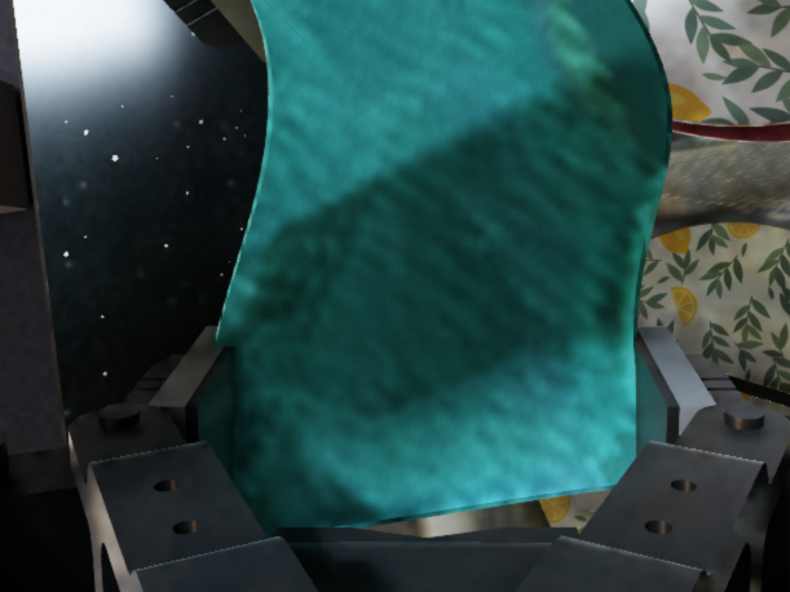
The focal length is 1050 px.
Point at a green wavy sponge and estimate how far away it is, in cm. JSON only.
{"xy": [485, 275], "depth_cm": 16.5}
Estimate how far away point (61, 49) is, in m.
0.322
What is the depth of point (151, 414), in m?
0.133
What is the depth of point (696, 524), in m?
0.095
